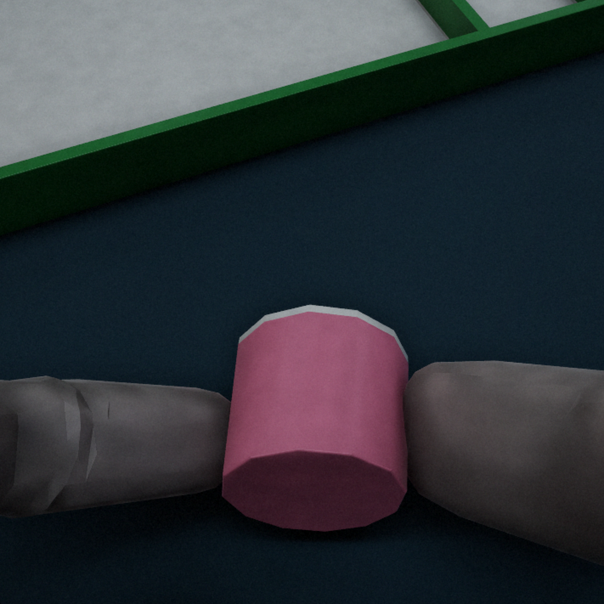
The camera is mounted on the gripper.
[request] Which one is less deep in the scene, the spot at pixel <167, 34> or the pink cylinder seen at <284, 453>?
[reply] the pink cylinder seen at <284, 453>
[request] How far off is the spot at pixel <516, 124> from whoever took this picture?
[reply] about 5.6 inches
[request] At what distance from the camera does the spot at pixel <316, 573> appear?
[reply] about 3.9 inches
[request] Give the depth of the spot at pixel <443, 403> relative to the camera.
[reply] about 3.2 inches
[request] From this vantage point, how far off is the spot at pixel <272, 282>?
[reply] about 4.9 inches
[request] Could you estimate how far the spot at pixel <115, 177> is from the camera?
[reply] about 5.2 inches
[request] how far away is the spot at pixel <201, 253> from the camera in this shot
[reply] about 5.1 inches
